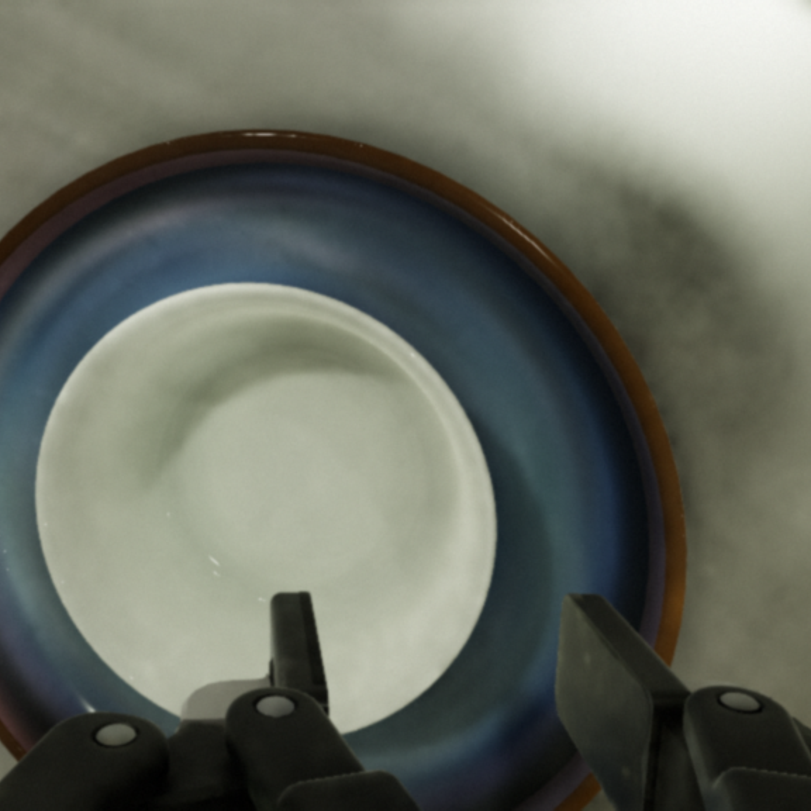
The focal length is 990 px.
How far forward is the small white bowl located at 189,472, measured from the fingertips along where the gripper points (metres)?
0.129 metres

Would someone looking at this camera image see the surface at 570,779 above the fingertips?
Nope

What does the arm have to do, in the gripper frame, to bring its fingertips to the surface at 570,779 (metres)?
Right by 0.055 metres; down by 0.079 metres; forward by 0.084 metres

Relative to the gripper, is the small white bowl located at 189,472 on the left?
Yep

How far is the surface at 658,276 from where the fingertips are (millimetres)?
143 millimetres

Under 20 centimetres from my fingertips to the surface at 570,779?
Yep

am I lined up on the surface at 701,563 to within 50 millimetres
Nope

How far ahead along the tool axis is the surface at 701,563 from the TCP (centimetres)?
10.3 centimetres

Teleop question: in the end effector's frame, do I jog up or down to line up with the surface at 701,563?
Down

